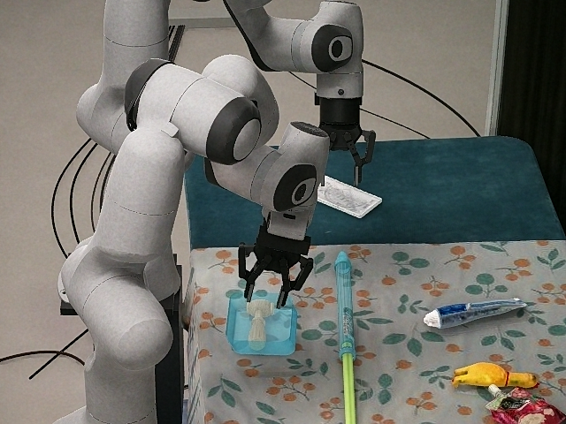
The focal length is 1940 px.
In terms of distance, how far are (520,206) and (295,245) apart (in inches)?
26.35

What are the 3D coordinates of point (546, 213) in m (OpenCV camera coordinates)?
(0.513, 0.003, 3.782)

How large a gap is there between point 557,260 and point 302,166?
2.166 feet

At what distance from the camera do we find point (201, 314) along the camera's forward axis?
11.498ft

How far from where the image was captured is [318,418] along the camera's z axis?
10.743 ft

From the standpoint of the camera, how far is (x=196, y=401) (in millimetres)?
3374

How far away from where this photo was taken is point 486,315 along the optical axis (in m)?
3.482

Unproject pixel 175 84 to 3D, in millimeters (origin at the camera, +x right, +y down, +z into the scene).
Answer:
(-158, -188, 2856)

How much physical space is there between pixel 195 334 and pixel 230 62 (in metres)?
0.722

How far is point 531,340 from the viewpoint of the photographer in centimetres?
345.3

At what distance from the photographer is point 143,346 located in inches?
112.79

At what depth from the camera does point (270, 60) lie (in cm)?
354.9

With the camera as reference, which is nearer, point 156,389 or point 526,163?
point 156,389

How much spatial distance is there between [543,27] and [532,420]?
3.323 feet

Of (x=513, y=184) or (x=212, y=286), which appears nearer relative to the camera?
(x=212, y=286)

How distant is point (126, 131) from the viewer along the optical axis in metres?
3.317

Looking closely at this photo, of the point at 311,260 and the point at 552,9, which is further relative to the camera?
the point at 552,9
